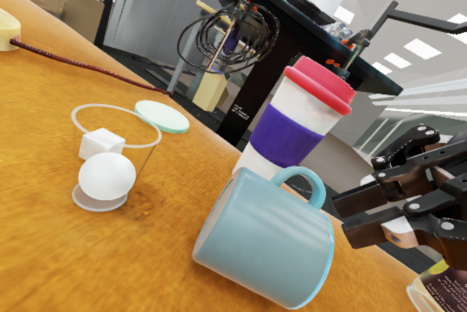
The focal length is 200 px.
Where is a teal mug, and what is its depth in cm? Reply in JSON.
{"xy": [265, 227], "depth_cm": 13.1}
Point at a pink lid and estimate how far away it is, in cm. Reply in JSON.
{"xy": [335, 95], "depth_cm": 21.6}
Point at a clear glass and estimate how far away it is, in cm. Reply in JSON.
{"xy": [105, 165], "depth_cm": 12.9}
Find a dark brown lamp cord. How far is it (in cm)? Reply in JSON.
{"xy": [49, 55], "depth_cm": 26.9}
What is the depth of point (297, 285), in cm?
13.3
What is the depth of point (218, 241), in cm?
12.7
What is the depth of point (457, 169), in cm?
13.4
